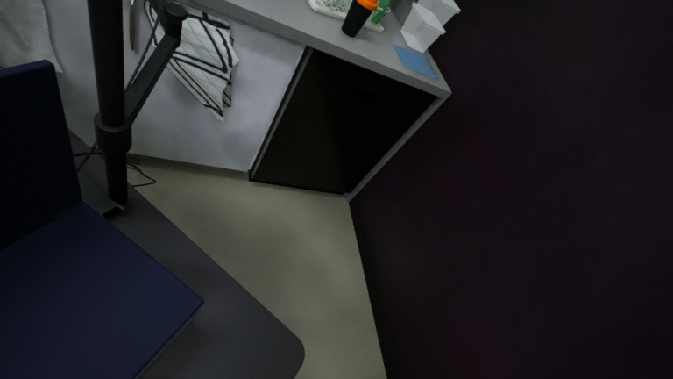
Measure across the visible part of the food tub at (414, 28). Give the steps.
Real span ≈ 16.9 cm
Edge pixels: (406, 19), (432, 42)
Apparent span = √((432 − 406)² + (42 − 19)²) = 35 px
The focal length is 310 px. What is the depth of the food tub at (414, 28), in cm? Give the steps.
Distance from the camera = focal length × real span / apparent span = 310 × 16.9 / 35 = 149.7 cm
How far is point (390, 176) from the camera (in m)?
1.65
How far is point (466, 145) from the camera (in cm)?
123.9
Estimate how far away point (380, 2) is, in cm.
126.4
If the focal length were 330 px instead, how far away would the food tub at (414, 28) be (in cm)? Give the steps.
Distance from the camera = focal length × real span / apparent span = 330 × 16.9 / 35 = 159.3 cm
